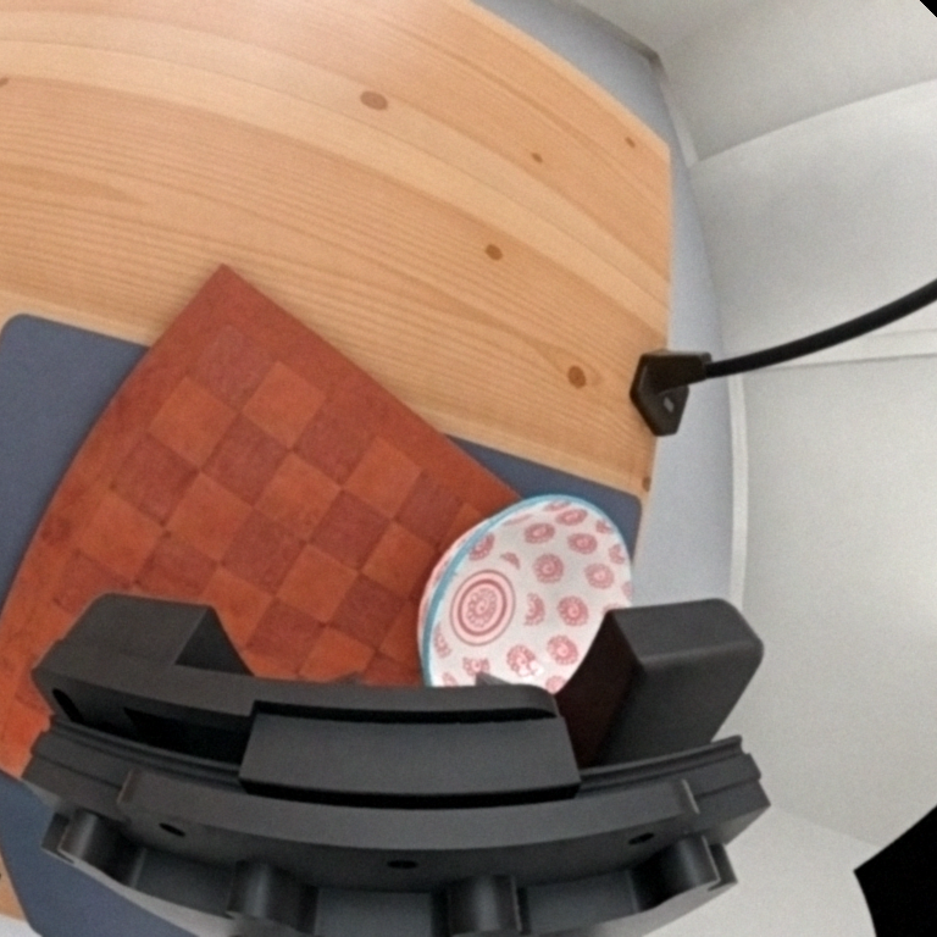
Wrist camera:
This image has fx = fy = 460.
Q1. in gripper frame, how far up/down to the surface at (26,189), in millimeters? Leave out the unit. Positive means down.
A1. -203

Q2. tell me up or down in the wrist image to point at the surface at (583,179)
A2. up

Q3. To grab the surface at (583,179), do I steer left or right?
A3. right

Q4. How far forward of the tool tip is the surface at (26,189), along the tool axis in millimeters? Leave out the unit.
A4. 68

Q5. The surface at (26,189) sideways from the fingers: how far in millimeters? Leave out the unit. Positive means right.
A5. -191

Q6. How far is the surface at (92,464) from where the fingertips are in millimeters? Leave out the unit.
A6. 157

